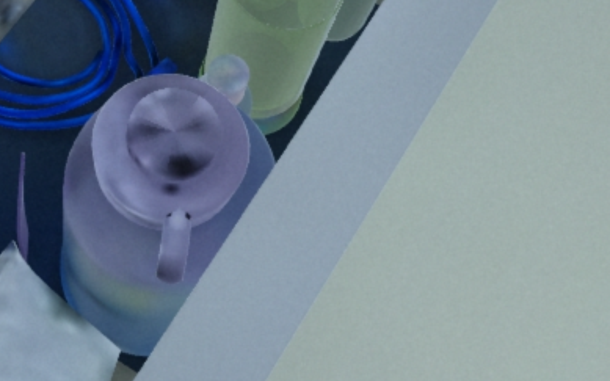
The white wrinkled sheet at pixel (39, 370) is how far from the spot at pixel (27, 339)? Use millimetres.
Approximately 19 mm.
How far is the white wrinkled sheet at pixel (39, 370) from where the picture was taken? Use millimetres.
Approximately 710 mm.
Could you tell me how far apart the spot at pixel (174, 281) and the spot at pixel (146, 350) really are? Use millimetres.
186 mm or so.
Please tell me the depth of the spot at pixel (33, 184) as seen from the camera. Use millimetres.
Looks like 855 mm.
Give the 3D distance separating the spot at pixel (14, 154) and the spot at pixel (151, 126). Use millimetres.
254 mm or so.
